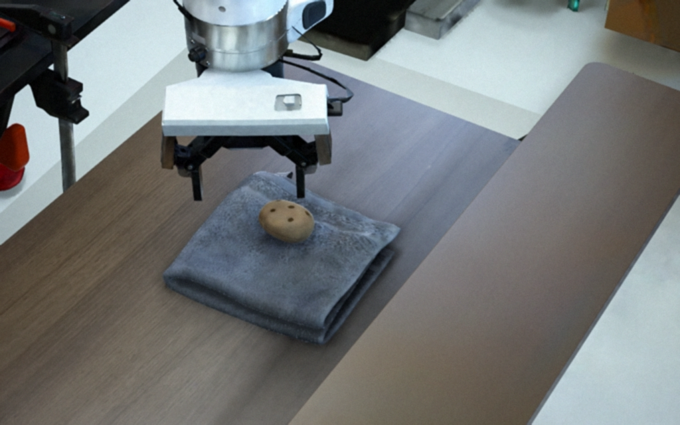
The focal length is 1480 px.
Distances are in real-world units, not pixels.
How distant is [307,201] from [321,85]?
0.267 meters

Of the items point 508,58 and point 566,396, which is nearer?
point 566,396

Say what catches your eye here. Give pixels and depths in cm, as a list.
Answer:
- grey towel [231,240]: 138.6 cm
- beige cookie [288,226]: 136.5 cm

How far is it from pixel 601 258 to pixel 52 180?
151.5cm

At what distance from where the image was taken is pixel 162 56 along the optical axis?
2880 mm

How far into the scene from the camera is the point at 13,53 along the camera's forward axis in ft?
4.990

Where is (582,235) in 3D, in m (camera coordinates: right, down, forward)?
(0.207, 0.020, 1.262)

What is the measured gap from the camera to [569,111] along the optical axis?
1400mm

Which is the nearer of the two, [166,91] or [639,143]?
[166,91]

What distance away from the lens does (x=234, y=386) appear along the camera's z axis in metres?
1.271

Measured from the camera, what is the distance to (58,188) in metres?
2.554

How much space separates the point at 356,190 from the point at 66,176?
0.346 metres

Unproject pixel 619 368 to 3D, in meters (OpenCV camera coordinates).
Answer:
(0.438, 0.245, 2.315)

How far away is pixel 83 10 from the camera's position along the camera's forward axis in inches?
62.58

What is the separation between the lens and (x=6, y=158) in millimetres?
1656

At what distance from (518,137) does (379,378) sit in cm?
169.5

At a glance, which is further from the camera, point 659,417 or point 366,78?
point 366,78

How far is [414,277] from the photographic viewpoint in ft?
3.944
